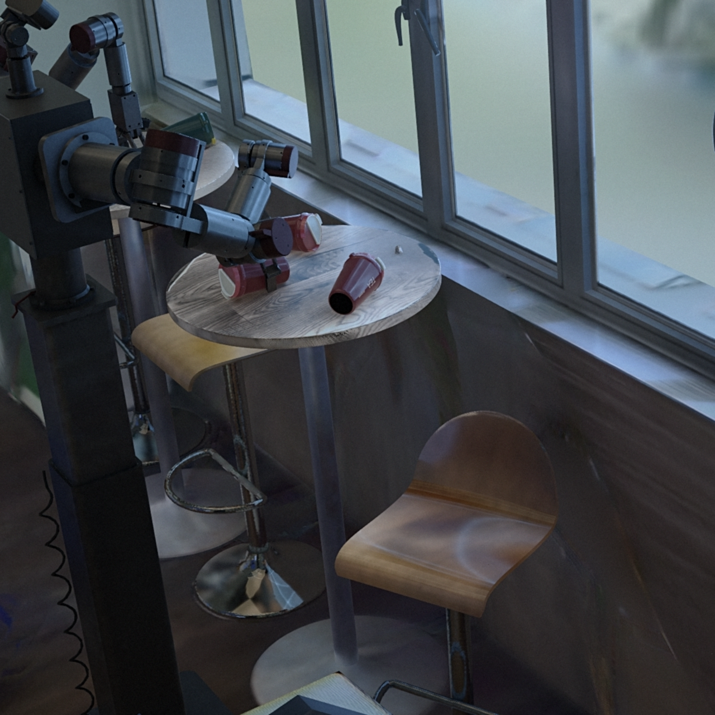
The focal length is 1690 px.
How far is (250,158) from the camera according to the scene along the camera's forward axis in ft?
10.945

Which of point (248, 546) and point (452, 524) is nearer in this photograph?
point (452, 524)

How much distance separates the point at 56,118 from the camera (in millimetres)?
3093

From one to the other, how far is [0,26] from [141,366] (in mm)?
2135

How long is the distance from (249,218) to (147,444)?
2.102 metres

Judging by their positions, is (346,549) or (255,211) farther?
(346,549)

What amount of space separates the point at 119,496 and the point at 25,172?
0.759 metres

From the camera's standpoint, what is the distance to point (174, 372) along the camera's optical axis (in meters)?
4.061

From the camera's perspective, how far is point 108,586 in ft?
11.715

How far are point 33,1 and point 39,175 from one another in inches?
12.60

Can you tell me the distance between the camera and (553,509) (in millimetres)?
3491

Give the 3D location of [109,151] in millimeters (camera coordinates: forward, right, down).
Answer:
(2972, -436, -363)

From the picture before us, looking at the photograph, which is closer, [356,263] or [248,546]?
[356,263]

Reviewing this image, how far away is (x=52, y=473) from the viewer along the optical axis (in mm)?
3558

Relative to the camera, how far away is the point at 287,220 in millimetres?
3758

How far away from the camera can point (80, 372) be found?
11.066 feet

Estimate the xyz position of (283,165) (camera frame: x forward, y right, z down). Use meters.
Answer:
(3.317, -0.145, -0.378)
